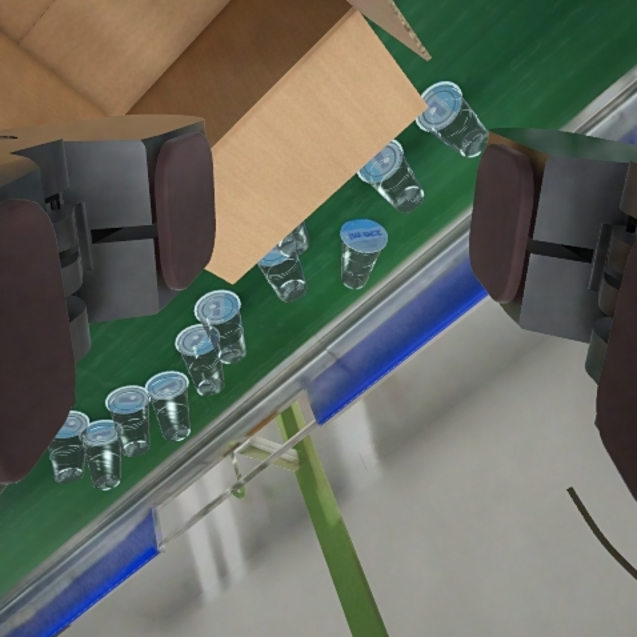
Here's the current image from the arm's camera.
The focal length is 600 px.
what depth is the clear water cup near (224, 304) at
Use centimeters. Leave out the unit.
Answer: 78.6
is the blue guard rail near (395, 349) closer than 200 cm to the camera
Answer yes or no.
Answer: yes
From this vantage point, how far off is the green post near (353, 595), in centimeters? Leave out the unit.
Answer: 99.1
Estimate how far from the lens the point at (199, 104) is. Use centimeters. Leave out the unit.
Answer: 45.4
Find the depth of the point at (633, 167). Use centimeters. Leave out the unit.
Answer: 8.8
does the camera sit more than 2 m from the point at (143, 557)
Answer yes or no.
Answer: no
